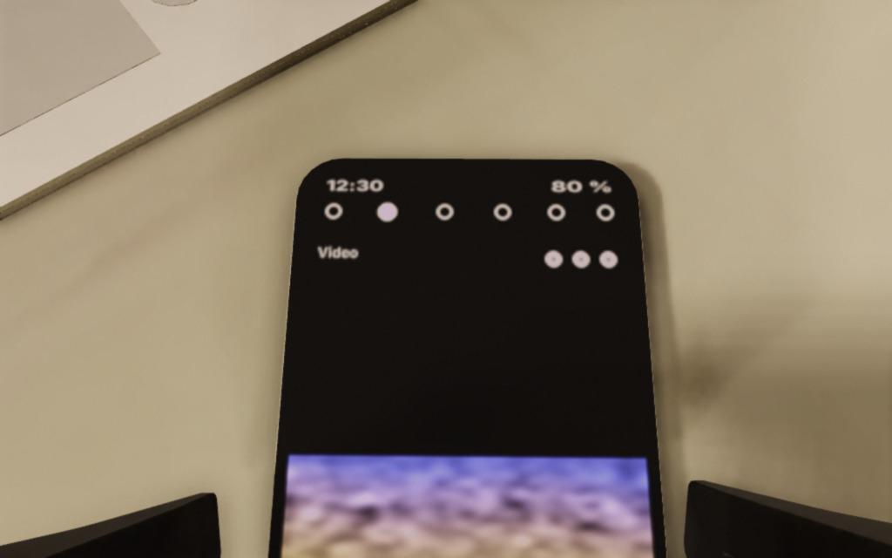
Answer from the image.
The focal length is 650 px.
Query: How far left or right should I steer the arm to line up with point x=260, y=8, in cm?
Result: left by 4.8 cm
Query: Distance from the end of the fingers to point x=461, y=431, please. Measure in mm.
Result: 18 mm
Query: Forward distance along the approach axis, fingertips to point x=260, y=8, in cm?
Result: 6.5 cm
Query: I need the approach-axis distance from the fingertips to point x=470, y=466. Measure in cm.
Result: 1.0 cm
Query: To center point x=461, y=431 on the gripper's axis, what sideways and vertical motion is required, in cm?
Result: right by 0.2 cm, up by 1.2 cm
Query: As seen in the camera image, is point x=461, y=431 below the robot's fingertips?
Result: no
